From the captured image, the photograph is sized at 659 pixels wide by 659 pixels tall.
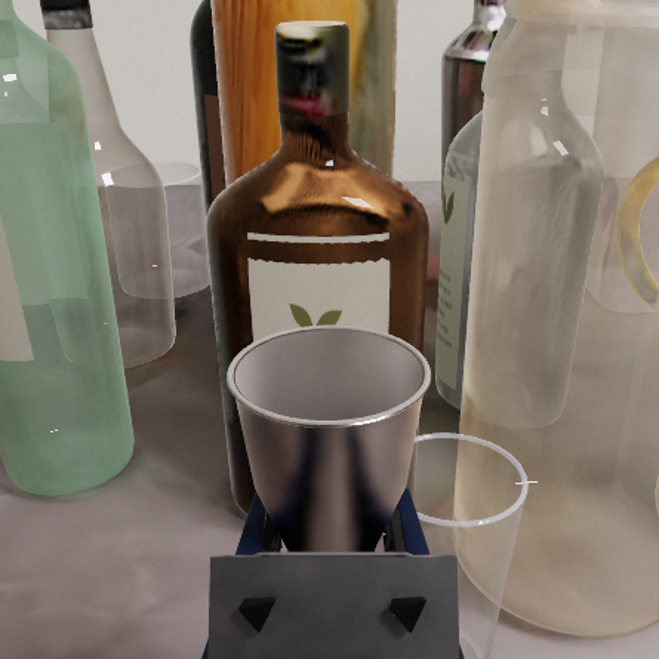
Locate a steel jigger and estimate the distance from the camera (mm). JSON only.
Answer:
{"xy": [323, 489], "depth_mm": 146}

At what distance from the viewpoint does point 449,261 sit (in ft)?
1.393

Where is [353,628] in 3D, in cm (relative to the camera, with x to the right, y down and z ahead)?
(0.3, 3.2, 7.9)

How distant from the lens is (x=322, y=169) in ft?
0.956

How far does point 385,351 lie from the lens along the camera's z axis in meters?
0.169

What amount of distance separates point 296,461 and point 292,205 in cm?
16.3

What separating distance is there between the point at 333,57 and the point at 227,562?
0.770 ft

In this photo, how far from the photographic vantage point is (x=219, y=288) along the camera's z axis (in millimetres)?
317

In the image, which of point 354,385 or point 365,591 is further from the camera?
point 354,385

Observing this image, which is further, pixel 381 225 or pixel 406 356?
pixel 381 225

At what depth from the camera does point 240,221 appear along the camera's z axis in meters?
0.297

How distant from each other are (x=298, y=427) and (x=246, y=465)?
22.2 cm

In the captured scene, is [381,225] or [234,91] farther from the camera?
[234,91]

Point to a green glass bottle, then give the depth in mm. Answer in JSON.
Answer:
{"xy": [25, 267], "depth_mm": 330}

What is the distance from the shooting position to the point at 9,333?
13.46 inches

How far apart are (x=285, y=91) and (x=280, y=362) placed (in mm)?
151

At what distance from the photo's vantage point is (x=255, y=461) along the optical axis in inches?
6.00

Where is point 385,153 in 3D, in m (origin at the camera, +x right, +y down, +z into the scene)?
(0.030, -0.093, 0.392)

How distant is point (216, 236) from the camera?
306mm
